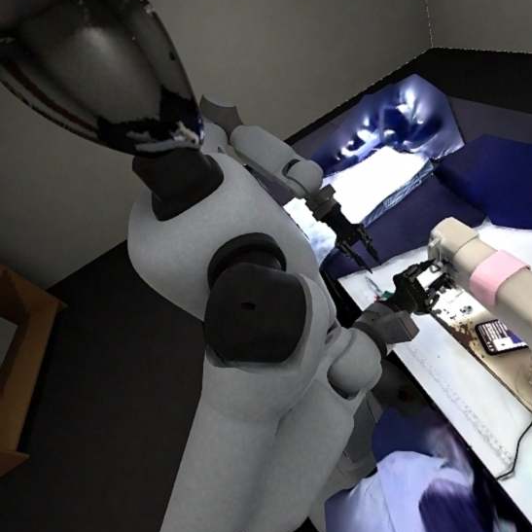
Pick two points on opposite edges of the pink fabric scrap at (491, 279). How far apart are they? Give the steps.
Physical size ~ 10.4 cm
Edges: (474, 296), (515, 256)
Size in pixels = sqrt((515 - 474)**2 + (296 - 256)**2) = 57 px
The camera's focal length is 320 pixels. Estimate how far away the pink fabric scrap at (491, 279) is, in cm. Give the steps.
Distance = focal length * physical size / size in pixels = 320 * 10.4 / 57 = 58.4 cm
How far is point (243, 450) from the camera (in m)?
0.305
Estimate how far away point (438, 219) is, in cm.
103.8
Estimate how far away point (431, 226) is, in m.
1.029
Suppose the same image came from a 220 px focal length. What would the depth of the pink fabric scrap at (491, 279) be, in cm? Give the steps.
Distance = focal length * physical size / size in pixels = 220 * 10.4 / 57 = 40.1 cm
